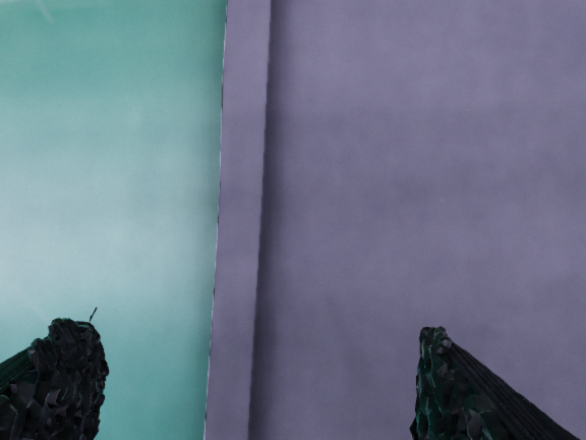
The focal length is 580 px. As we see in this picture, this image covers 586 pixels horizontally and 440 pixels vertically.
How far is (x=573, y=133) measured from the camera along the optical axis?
165mm

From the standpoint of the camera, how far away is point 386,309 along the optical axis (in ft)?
0.540

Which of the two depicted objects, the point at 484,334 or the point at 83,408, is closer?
the point at 83,408

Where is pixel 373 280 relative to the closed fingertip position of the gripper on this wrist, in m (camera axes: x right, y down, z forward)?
(0.029, -0.006, 0.066)

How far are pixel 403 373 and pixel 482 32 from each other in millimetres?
99

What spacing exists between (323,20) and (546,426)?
0.423 feet

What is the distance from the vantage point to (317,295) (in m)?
0.164

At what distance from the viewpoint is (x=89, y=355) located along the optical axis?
0.310ft

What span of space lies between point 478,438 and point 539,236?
108 mm

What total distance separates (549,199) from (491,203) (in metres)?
0.016

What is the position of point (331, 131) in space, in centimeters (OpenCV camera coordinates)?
(1.1, -2.5, 16.5)

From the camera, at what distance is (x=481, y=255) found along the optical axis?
16.5cm

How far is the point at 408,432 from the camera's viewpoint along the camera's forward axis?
0.164 m

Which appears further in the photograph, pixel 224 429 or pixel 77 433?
pixel 224 429

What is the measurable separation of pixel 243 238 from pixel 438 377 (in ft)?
0.260

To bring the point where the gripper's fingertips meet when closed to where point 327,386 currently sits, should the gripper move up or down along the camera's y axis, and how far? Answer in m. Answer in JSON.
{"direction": "down", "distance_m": 0.024}

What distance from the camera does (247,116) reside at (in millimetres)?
155

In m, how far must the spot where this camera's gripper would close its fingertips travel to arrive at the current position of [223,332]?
0.057

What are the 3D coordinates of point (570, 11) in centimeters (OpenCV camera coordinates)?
(7.8, -5.9, 16.5)

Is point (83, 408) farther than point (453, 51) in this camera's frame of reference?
No

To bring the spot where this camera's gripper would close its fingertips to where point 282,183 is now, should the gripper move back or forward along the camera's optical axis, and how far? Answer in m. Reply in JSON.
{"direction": "forward", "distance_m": 0.066}

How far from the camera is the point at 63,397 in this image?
0.276 ft

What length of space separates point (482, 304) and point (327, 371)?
0.157 feet

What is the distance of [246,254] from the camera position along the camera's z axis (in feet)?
0.507

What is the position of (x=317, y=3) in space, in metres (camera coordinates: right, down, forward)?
(0.007, -0.061, 0.165)
